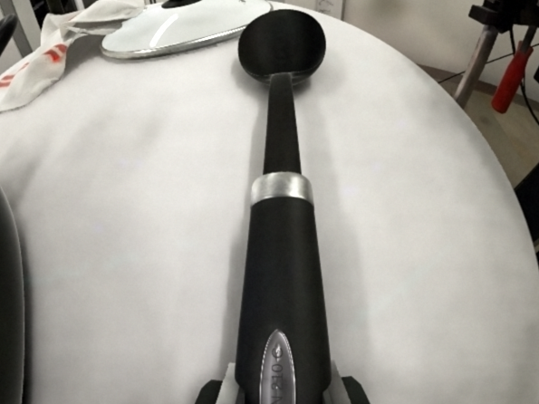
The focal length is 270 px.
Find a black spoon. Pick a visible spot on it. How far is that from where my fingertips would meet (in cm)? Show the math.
Where the fingertips would meet: pixel (281, 381), depth ≈ 7.4 cm
Black spoon: pixel (271, 340), depth ≈ 6.3 cm
Forward = object depth - fingertip depth = 6.3 - 7.4 = -1.1 cm
Right of the fingertips ≈ -0.3 cm
Down from the fingertips ≈ -2.5 cm
Total distance = √(forward² + right² + down²) = √((-1.1)² + (-0.3)² + (-2.5)²) = 2.7 cm
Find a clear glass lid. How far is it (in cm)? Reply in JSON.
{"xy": [160, 36], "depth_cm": 23.5}
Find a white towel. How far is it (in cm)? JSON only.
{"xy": [55, 41], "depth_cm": 26.2}
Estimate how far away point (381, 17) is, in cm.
133.4
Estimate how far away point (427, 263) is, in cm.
11.5
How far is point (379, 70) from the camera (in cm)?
22.0
